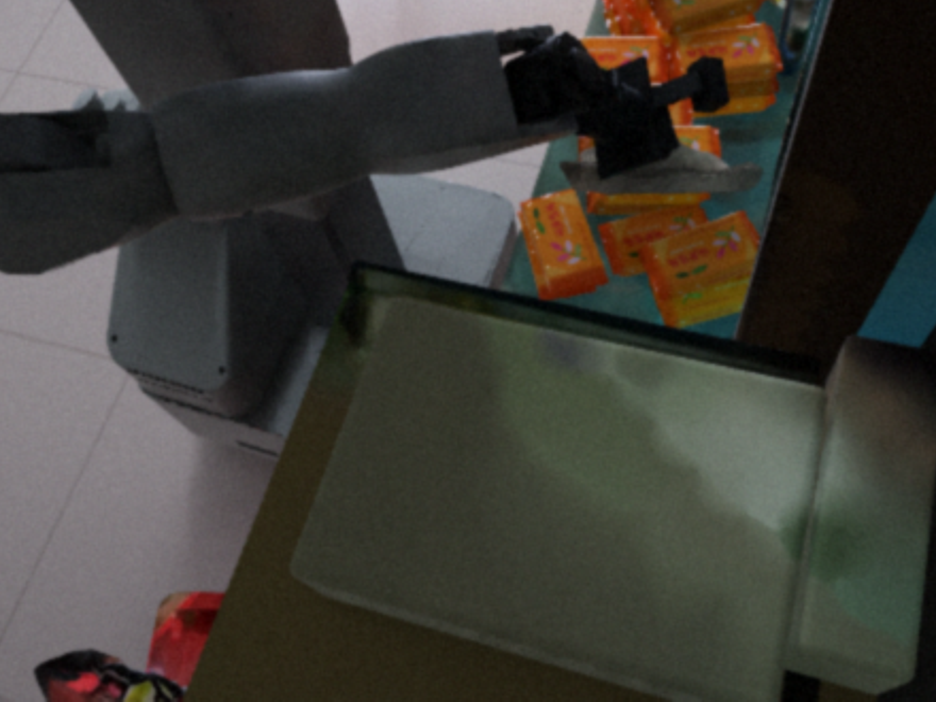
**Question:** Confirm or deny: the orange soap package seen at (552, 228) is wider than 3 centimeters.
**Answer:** yes

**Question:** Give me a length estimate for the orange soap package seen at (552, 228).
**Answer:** approximately 12.1 centimeters

